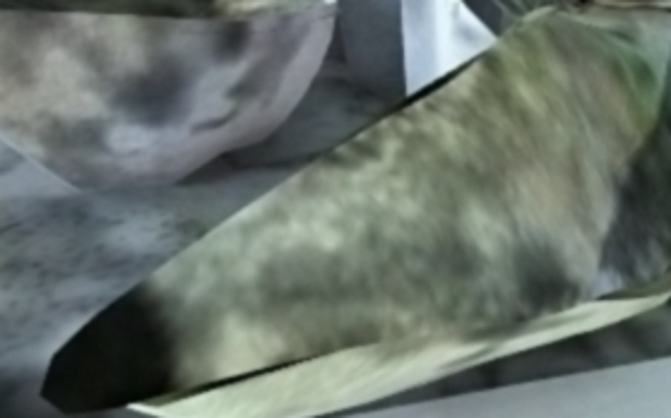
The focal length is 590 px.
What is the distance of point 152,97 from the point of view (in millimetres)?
115

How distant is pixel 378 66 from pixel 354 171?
14.2 cm

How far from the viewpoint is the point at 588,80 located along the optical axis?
0.284 feet

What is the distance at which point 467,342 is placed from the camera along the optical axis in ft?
0.196

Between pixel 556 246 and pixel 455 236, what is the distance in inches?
0.53

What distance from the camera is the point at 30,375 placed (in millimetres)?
100

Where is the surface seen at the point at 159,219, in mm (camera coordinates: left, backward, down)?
(34, -135, 4)

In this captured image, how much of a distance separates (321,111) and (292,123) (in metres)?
0.011

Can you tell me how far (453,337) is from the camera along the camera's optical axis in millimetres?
58

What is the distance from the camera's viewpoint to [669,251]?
83 mm

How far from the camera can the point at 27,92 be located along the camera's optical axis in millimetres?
111

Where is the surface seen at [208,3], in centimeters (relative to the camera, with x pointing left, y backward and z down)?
(2.4, -14.8, -4.3)

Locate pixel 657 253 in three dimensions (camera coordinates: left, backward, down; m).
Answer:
(-0.048, -0.080, 0.006)

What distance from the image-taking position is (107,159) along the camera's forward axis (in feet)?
0.429

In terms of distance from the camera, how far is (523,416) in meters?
0.070
